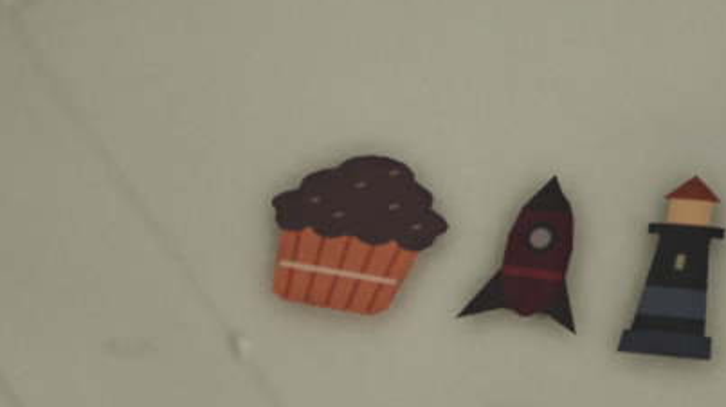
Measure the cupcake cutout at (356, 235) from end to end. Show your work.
Actual size ≈ 4.5 cm
Opposite edges: (281, 235), (441, 235)
Size in pixels = 441 - 281 = 160 px
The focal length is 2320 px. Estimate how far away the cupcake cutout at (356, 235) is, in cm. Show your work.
Distance from the camera = focal length · actual size / size in pixels = 2320 · 4.5 / 160 = 65.2 cm
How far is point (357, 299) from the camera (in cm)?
63.3
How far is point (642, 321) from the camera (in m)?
0.615
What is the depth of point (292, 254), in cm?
64.1
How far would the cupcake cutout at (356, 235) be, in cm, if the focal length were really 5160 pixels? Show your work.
Distance from the camera = focal length · actual size / size in pixels = 5160 · 4.5 / 160 = 145.1 cm
